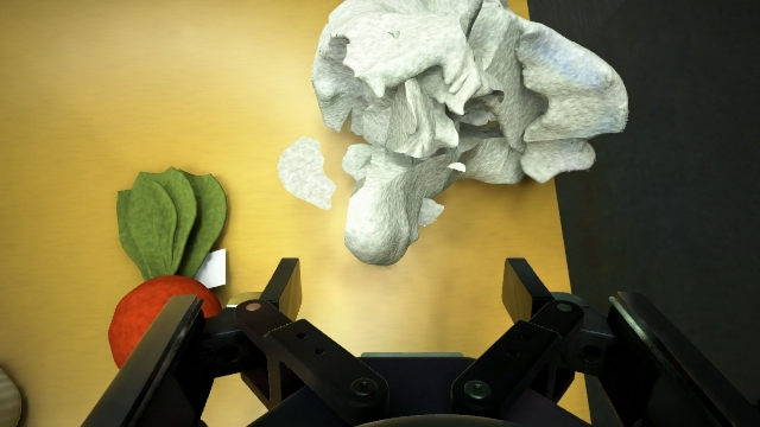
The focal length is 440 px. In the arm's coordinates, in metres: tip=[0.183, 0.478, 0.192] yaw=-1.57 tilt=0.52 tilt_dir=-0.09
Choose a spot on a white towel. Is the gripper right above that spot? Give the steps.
White towel: pixel (394, 71)
Where the gripper would land: (383, 288)
Offset right in the image ≈ -0.003 m
Offset up in the image ≈ 0.094 m
Image right, in the arm's axes = (cos(yaw), sin(yaw)) = (cos(-1.57), sin(-1.57)) = (0.001, -1.000)
Image up, in the arm's axes = (-sin(yaw), cos(yaw)) = (1.000, 0.001)
Move = offset right × image right + offset up × image up = -0.003 × (0.001, -1.000) + 0.094 × (1.000, 0.001) = (0.094, 0.003) m
Target = tip + move = (0.183, 0.478) + (0.094, 0.003) = (0.277, 0.481) m
Length of the move = √(0.094² + 0.003²) = 0.094 m
Lined up (within 0.02 m)? 0.094 ≥ 0.02, so no
